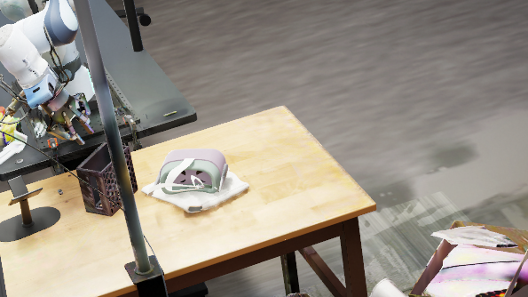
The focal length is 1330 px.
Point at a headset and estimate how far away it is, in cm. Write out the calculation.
Pixel: (195, 162)
Opposite edges: (159, 172), (227, 170)
Apparent span = sqrt((227 - 159)**2 + (172 - 170)**2) = 68 px
Real span ~ 17.6 cm
Depth = focal length * real span / apparent span = 1330 * 17.6 / 68 = 344.2 cm
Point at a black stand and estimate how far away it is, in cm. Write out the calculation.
Pixel: (21, 226)
Opposite edges: (10, 179), (32, 234)
Apparent span = sqrt((32 - 10)**2 + (234 - 179)**2) = 59 px
Real span ~ 15.1 cm
Depth = focal length * real span / apparent span = 1330 * 15.1 / 59 = 340.4 cm
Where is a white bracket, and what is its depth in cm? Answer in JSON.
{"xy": [16, 147], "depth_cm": 381.4}
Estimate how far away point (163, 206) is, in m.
3.380
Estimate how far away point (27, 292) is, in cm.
315.1
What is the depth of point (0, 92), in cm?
414.5
